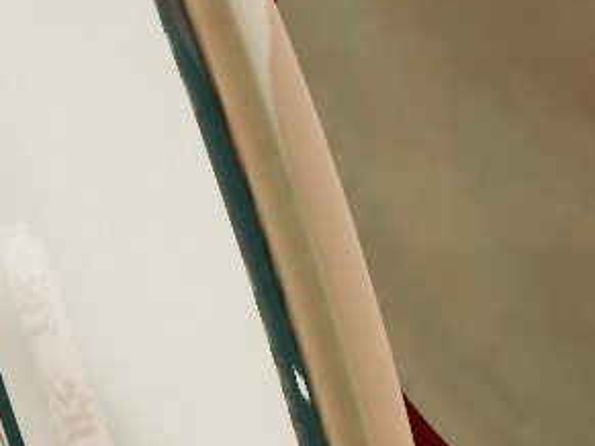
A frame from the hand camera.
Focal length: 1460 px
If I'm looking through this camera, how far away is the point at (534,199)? 0.213 metres
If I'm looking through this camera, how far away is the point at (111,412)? 0.172 metres
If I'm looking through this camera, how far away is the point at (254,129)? 0.069 metres
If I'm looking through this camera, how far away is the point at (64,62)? 0.146 metres
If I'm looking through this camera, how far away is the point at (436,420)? 0.240 metres
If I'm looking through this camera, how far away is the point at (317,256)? 0.070 metres
